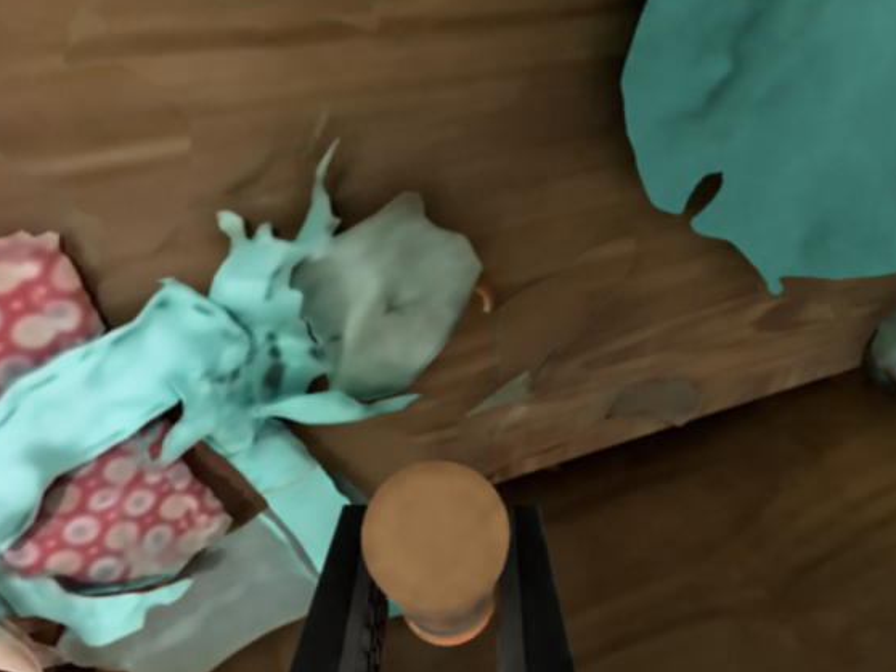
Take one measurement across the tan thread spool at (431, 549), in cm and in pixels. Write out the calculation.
Physical size ≈ 2.0 cm
Opposite edges: (361, 532), (502, 567)
Size in the image = √((502 - 361)² + (567 - 532)²) = 145 px
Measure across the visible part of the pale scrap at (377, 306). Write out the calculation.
Physical size ≈ 5.8 cm
Opposite edges: (318, 345), (472, 247)
Size in the image = √((472 - 318)² + (345 - 247)²) = 183 px
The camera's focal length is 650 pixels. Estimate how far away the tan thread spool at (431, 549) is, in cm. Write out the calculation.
Depth = focal length · physical size / size in the image = 650 · 2.0 / 145 = 9.0 cm
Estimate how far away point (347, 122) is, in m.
0.17
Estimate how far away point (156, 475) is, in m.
0.21
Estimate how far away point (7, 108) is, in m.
0.14
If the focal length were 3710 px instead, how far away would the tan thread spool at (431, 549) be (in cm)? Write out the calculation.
Depth = focal length · physical size / size in the image = 3710 · 2.0 / 145 = 51.2 cm
